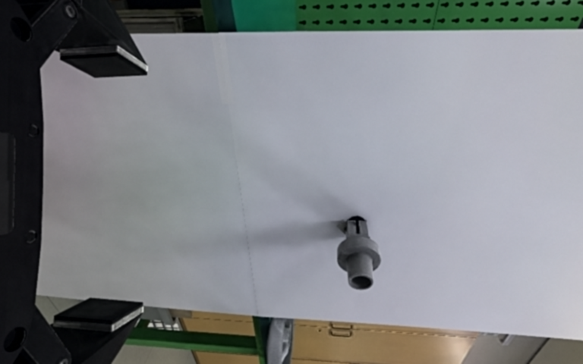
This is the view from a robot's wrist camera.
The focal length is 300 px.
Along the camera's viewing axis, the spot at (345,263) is 19.2 in out.
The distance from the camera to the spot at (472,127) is 16.7 in.
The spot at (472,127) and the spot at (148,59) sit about 18.0 in from each other.
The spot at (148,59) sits 16.4 in from the camera.
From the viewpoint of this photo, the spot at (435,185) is 18.9 in away.
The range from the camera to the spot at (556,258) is 21.3 in.
